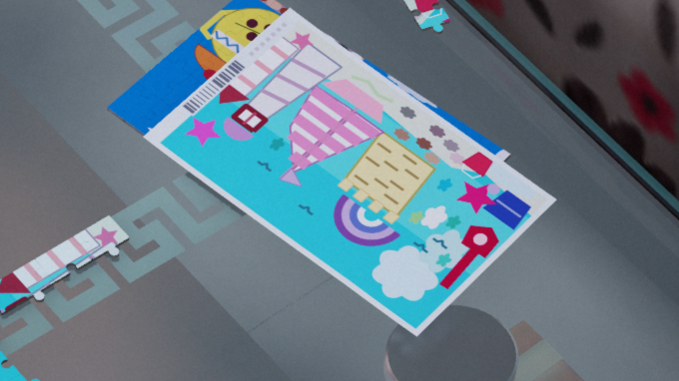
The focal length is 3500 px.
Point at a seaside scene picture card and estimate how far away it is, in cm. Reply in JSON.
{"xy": [261, 142], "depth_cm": 159.3}
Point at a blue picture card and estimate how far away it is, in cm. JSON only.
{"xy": [259, 7], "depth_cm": 164.5}
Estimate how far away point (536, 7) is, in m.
1.847
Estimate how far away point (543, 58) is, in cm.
187.2
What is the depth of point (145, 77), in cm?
161.6
